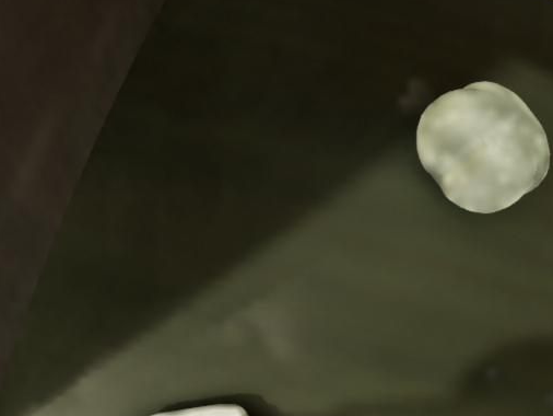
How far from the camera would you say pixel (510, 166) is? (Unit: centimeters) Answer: around 18.9 cm
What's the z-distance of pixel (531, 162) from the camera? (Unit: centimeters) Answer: around 18.8 cm
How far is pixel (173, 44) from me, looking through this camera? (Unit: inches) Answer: around 9.6 in
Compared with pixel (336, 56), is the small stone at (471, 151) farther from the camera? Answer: no
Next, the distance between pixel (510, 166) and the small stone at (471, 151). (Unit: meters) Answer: around 0.018 m
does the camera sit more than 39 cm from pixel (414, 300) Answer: no
